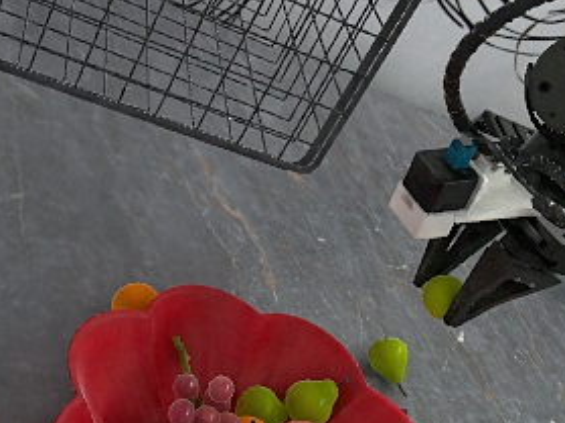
distance camera to pixel (108, 419)	55.8 cm
the green fake pear at (385, 355) camera range	71.8 cm
depth reading for pixel (416, 67)	120.6 cm
pixel (11, 88) depth from viewpoint	78.0 cm
lens-to-pixel (430, 355) distance	78.8 cm
range to pixel (316, 83)	107.0 cm
